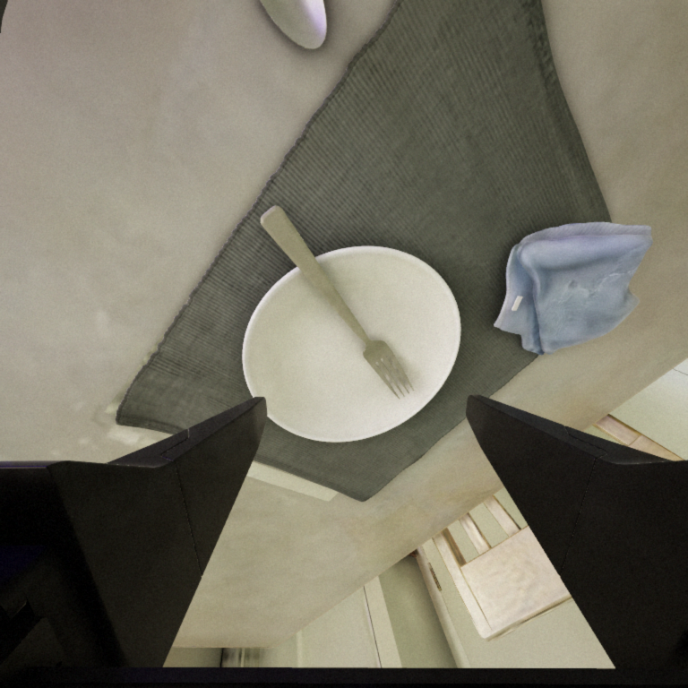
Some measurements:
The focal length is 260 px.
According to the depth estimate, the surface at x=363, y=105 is 166 millimeters from the camera.
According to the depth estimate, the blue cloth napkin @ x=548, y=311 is 247 millimeters from the camera.
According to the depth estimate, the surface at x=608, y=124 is 205 millimeters from the camera.
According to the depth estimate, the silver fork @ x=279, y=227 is 160 millimeters from the camera.
